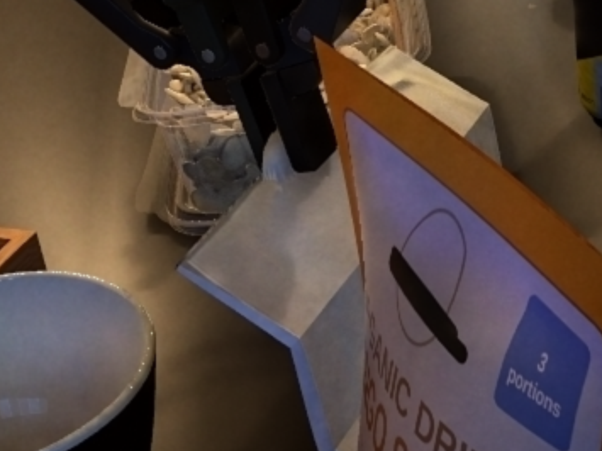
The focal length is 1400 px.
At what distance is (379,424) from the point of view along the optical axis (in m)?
0.305

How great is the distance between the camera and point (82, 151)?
74.4cm

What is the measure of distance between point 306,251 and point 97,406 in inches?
4.17

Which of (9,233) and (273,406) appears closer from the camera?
(273,406)

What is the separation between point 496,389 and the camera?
0.261 meters

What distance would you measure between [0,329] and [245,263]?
0.378 ft

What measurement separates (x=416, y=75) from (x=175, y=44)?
0.119m

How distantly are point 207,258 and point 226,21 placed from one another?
88 mm

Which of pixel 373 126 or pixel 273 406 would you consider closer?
pixel 373 126

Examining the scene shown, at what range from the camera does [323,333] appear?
0.439 metres

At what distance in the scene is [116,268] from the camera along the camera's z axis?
2.076ft

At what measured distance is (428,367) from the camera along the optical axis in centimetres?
28.1

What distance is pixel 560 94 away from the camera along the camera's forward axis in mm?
716

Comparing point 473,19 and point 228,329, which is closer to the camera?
point 228,329

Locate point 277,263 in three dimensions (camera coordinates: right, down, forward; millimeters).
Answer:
(-8, 12, 443)

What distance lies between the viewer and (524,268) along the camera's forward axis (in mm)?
254

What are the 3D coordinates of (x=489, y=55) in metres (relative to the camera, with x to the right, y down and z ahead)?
(0.103, -0.094, 0.771)
